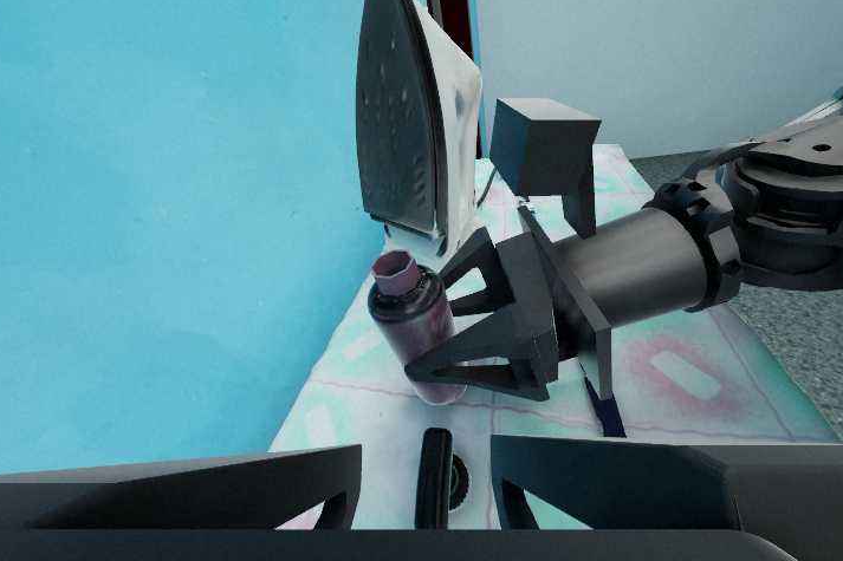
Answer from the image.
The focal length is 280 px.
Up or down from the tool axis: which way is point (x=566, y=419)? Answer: down
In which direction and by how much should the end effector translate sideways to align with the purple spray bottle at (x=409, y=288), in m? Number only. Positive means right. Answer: -0.010
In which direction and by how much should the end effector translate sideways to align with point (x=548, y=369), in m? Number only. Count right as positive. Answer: 0.057
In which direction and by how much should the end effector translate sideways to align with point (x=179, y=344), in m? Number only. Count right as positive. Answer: -0.172
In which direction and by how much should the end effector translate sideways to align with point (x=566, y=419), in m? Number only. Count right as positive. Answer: 0.093
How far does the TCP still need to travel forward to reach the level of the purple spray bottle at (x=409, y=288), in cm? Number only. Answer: 4.4
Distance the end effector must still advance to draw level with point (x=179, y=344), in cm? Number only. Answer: 9.7
